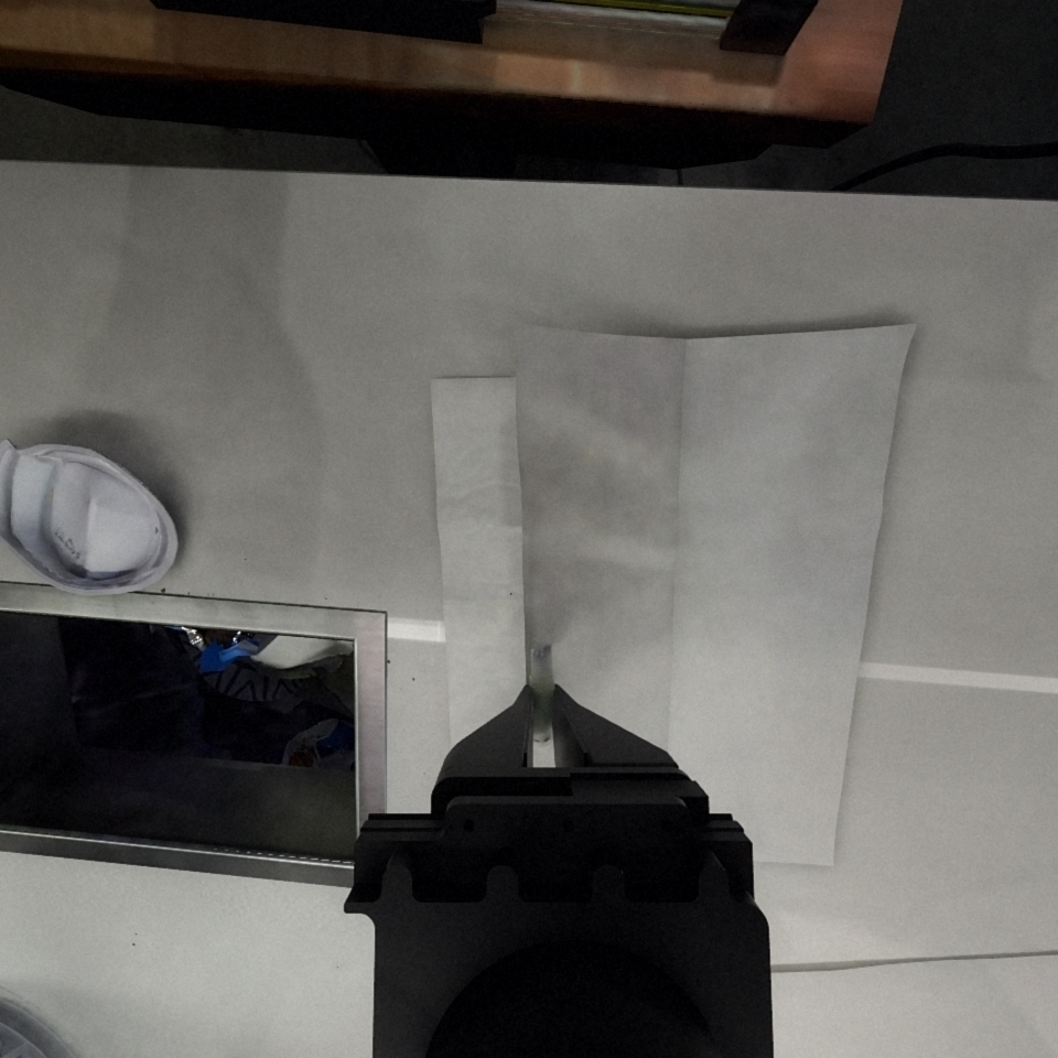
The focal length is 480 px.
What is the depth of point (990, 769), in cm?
25.6
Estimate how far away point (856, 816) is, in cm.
26.7
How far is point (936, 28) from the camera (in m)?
0.865
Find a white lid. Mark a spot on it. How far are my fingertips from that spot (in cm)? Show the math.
Where the fingertips would meet: pixel (542, 701), depth ≈ 19.2 cm
White lid: pixel (97, 505), depth ≈ 23.3 cm
Forward = object depth − fingertip depth = 23.3 − 19.2 = 4.1 cm
Right of the fingertips ≈ -21.5 cm
Down from the fingertips ≈ -8.0 cm
Total distance = √(forward² + right² + down²) = √(4.1² + (-21.5)² + (-8.0)²) = 23.3 cm
